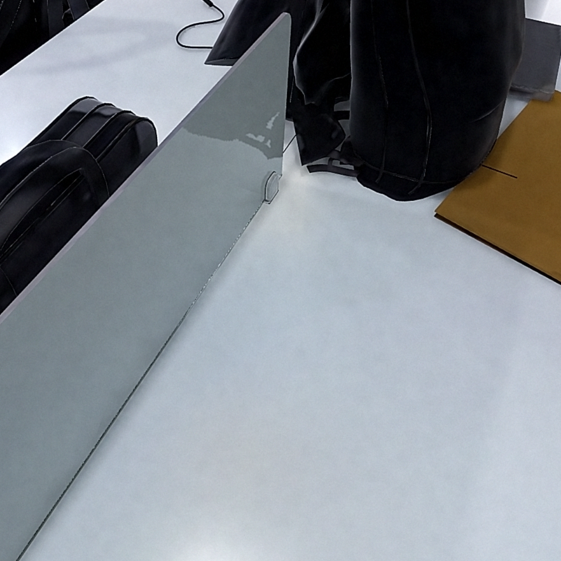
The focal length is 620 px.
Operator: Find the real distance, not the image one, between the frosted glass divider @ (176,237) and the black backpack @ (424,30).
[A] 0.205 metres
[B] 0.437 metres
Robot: B
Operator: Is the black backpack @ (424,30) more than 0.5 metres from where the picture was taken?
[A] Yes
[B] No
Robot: A
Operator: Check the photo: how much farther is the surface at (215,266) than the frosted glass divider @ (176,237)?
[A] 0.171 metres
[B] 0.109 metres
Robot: A
